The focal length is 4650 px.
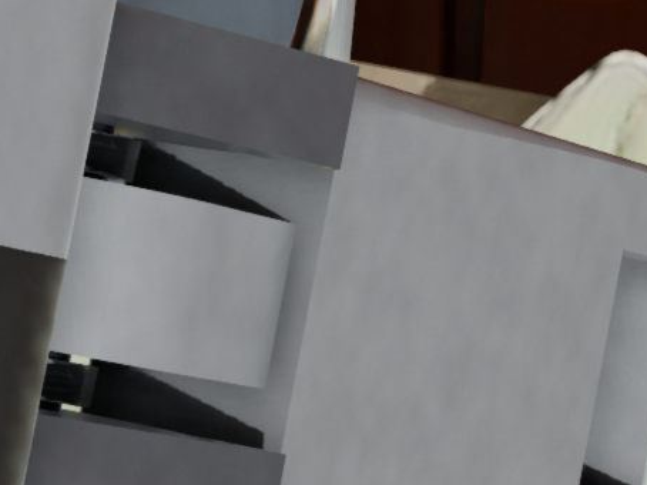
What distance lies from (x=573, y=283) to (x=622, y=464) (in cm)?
3.4

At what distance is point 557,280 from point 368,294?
34 millimetres

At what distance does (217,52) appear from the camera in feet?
1.090

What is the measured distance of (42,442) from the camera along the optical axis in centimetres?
32.4

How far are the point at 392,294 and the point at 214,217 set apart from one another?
2.7 cm

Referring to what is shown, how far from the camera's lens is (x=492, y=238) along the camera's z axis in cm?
37.4

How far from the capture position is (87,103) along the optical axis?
30.4cm

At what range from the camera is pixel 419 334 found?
0.365 m

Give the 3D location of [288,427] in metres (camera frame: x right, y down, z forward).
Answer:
(-0.003, 0.014, 0.348)

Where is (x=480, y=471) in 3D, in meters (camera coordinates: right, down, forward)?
(0.013, 0.019, 0.379)

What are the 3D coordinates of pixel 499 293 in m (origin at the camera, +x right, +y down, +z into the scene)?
(0.014, 0.004, 0.376)

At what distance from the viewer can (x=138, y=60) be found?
1.070 feet

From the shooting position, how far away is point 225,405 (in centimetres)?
35.0

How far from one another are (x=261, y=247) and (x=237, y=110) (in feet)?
0.047

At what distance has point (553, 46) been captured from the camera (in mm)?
781

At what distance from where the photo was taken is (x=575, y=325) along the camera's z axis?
0.390 meters
